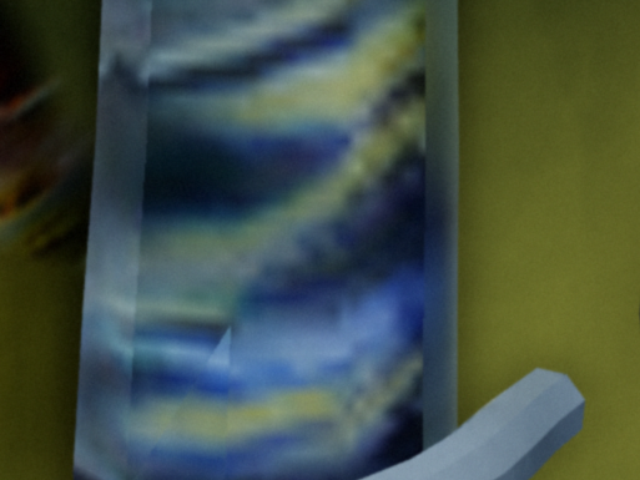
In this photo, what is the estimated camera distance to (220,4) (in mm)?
146

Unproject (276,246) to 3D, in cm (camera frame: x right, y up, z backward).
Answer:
(-0.4, -0.1, -14.7)

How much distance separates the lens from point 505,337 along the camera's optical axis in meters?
0.188

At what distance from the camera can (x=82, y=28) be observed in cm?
17.5

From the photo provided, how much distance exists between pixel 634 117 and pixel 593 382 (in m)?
0.029

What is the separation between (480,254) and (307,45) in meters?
0.047

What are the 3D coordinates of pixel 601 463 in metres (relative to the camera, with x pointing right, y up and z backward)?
(0.031, -0.025, -0.193)

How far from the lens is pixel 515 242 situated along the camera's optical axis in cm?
18.7

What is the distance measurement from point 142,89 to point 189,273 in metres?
0.017

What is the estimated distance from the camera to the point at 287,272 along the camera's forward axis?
5.78 inches

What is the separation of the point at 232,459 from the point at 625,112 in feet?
0.212

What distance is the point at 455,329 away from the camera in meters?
0.161

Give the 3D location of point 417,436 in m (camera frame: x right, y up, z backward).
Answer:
(0.009, -0.017, -0.153)

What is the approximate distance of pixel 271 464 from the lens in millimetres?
147

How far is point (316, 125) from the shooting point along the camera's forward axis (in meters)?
0.147

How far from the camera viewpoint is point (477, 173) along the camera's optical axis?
0.184 meters

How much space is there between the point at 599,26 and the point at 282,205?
53 mm

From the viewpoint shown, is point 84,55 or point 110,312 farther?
point 84,55
